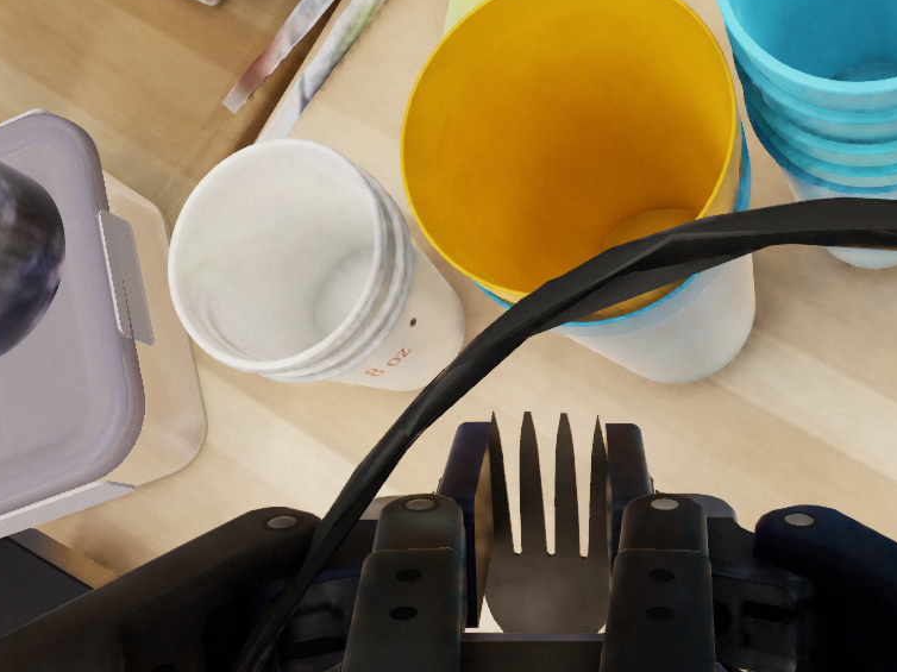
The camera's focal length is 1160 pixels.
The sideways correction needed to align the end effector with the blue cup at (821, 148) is 7.0 centimeters right.
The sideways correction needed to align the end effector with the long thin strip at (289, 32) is 13.1 centimeters left.
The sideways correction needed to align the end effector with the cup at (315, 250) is 9.9 centimeters left.
